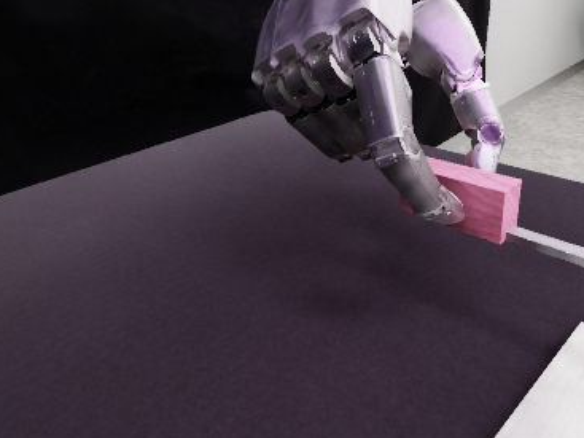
extra depth of point (252, 188) over point (401, 168) (centimetres) ... 26.6
point (465, 26)/the pink block at pixel (490, 204) farther from lens ... point (465, 26)
nearer to lens (point (280, 24) / point (328, 166)) ... point (280, 24)
point (221, 206) camera range (centimetres) ... 40.1
